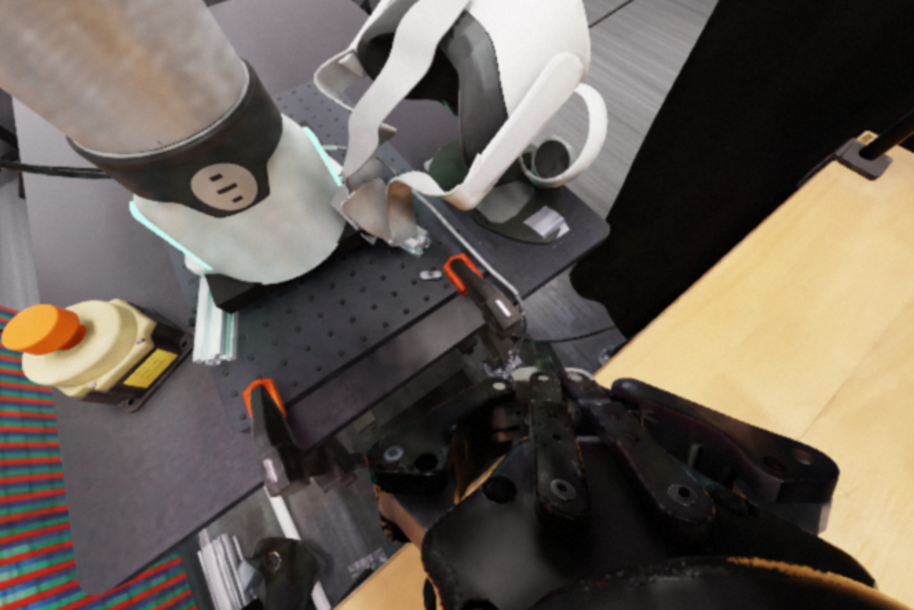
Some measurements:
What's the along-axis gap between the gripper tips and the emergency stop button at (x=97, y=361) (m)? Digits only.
0.067

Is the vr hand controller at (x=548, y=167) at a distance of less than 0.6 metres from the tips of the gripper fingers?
yes

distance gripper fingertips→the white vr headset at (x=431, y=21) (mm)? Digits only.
236

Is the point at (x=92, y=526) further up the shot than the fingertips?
no

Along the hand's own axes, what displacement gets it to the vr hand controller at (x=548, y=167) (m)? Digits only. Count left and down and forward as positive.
[-0.039, -0.128, 0.206]

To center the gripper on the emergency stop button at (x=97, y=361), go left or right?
left

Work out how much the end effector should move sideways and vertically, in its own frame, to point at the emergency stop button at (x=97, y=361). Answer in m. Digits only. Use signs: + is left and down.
[0.358, 0.043]

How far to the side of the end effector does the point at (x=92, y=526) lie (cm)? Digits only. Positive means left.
36.3

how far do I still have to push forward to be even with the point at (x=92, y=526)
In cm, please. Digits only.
3.3

